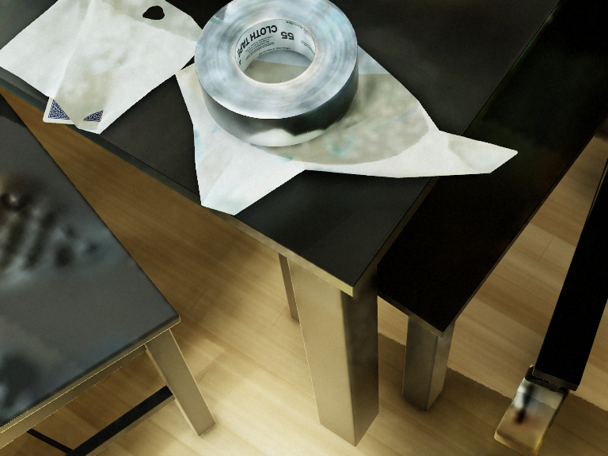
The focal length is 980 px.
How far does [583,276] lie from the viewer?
4.923 feet

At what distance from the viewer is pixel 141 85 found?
968mm

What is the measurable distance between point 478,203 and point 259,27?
1.366 feet

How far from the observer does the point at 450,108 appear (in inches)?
36.85

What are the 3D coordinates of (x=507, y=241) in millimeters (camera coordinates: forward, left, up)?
(1199, -249, -16)

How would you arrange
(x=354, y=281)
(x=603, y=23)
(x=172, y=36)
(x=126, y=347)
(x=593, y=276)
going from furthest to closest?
1. (x=593, y=276)
2. (x=603, y=23)
3. (x=126, y=347)
4. (x=172, y=36)
5. (x=354, y=281)

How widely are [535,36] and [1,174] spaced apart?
2.331 feet

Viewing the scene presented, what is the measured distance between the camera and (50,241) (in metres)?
1.24

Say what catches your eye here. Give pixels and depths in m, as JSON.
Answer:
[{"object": "white napkin", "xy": [72, 36], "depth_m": 1.004}]

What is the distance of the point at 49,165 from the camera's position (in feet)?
4.22

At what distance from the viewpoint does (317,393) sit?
1417mm

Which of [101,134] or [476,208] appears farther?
[476,208]

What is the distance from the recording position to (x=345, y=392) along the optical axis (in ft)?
4.31

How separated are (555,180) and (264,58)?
450 mm

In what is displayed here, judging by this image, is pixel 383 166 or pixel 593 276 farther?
pixel 593 276

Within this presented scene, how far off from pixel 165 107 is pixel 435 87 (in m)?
0.27

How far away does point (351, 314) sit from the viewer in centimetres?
109.4

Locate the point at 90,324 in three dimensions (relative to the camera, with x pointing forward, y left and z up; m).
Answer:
(1.179, 0.257, -0.116)
